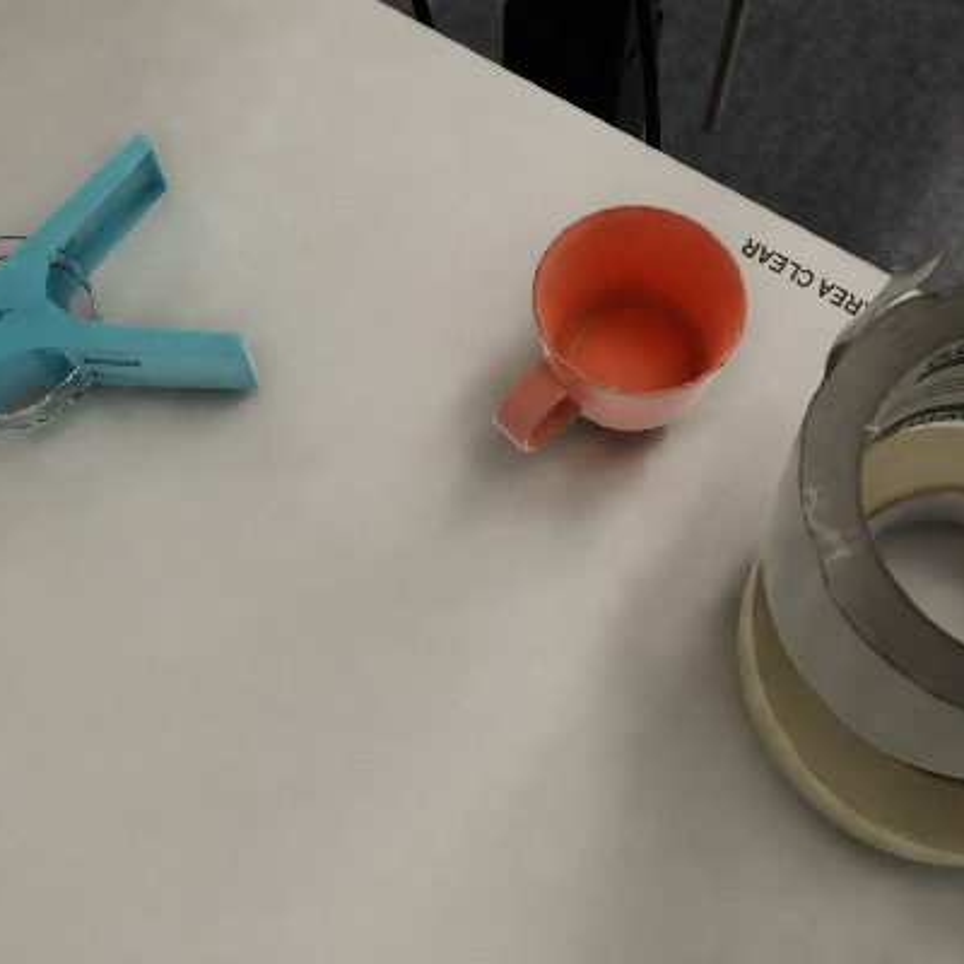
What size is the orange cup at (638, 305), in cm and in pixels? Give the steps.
Actual size: about 6.2 cm
Opposite edges: (604, 426), (665, 210)
Apparent size = sqrt((665 - 604)^2 + (426 - 210)^2) = 224 px
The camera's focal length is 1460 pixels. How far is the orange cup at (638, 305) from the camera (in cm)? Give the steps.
Depth = focal length * actual size / apparent size = 1460 * 6.2 / 224 = 40.4 cm
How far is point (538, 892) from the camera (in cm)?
37.6
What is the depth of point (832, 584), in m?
0.293
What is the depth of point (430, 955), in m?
0.369
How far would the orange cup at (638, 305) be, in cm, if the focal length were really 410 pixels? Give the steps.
Depth = focal length * actual size / apparent size = 410 * 6.2 / 224 = 11.3 cm
